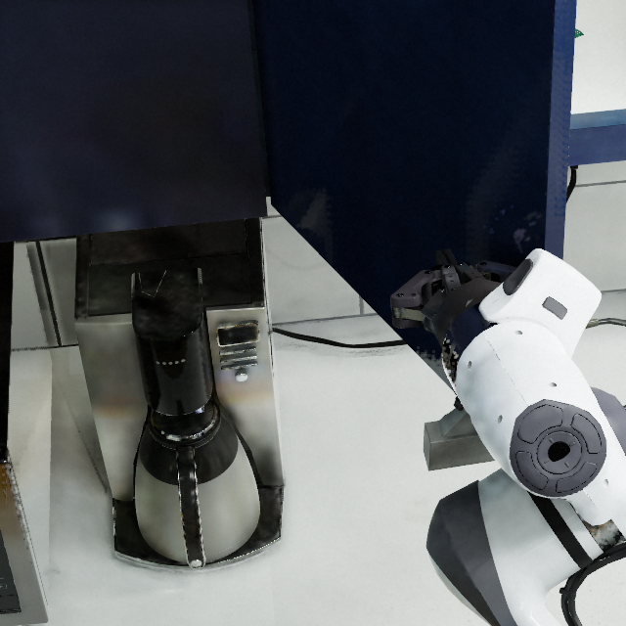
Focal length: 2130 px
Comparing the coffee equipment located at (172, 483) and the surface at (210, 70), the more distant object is the coffee equipment located at (172, 483).
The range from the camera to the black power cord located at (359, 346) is 9.0 ft.
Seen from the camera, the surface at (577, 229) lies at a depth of 9.0 ft.
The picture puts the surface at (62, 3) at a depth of 6.4 ft.
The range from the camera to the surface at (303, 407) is 9.0 ft.
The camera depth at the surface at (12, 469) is 7.6 ft.
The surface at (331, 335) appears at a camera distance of 9.2 ft.
